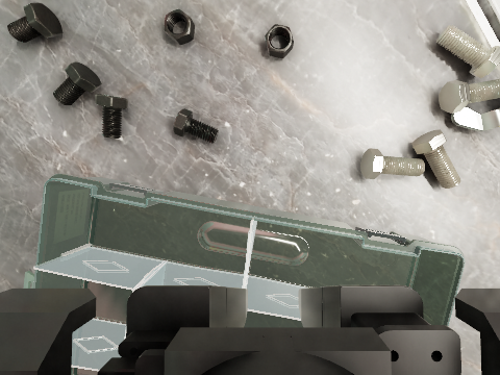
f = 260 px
Which horizontal and vertical shift centers the end effector on the black screw at pixel (x=35, y=15)?
1: left by 179 millimeters, then up by 198 millimeters
2: right by 179 millimeters, then up by 198 millimeters
3: right by 179 millimeters, then down by 198 millimeters
4: left by 179 millimeters, then down by 198 millimeters
1
Checking alignment with the silver screw at pixel (x=470, y=48): does the arm go left or right?
1: left
2: right
2
How far away from the fingertips is the silver wing nut at pixel (x=484, y=124)?
1: 212 millimeters
2: 132 millimeters
1
Robot, how far up or down in your own frame do you need to shift to line up with the silver screw at pixel (x=470, y=48)?
1: down by 175 millimeters
2: up by 175 millimeters
2
Give me the side offset to point (x=264, y=124), measured from the fingertips. In millimetres, please.
Left by 7 millimeters.
Which vertical way does the arm shift, in its camera's picture, to aim straight at point (x=333, y=64)?
1: down
2: up
2
